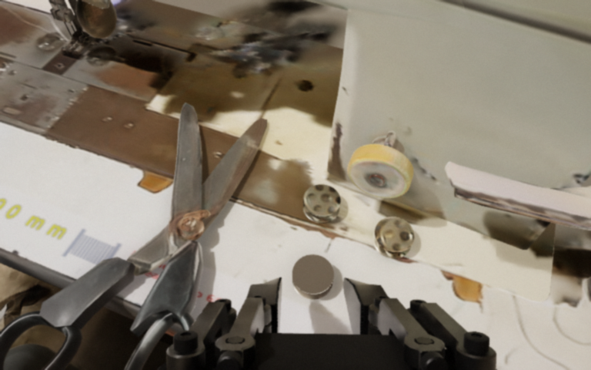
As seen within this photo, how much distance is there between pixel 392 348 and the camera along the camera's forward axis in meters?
0.132

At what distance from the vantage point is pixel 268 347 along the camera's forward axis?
131 mm

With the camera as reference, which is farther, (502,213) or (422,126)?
(502,213)

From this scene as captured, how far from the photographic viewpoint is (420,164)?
260 millimetres

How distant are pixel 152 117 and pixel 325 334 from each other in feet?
0.825

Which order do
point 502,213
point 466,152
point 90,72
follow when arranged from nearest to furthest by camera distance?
point 466,152, point 502,213, point 90,72

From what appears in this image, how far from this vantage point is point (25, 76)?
365 millimetres

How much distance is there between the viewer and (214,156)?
317 millimetres

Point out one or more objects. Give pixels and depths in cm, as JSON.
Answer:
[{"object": "metal bobbin", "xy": [319, 277], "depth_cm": 25.4}, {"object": "dark grey scissors", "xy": [79, 300], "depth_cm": 24.6}, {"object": "sewing machine lever", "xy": [578, 210], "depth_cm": 20.7}, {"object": "yellow rimmed wheel", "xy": [394, 176], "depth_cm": 24.1}]

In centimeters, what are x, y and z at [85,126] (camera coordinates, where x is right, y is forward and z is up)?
(-15.9, 33.3, 4.4)

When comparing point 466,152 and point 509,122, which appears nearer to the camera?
point 509,122

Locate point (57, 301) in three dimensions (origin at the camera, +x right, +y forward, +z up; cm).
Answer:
(-13.3, 24.5, -6.5)

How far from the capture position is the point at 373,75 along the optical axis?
0.231m

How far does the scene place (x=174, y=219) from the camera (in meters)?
0.276

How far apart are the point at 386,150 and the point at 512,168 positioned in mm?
67

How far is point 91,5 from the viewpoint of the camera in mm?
270

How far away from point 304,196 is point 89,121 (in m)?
0.180

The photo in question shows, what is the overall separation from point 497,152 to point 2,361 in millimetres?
285
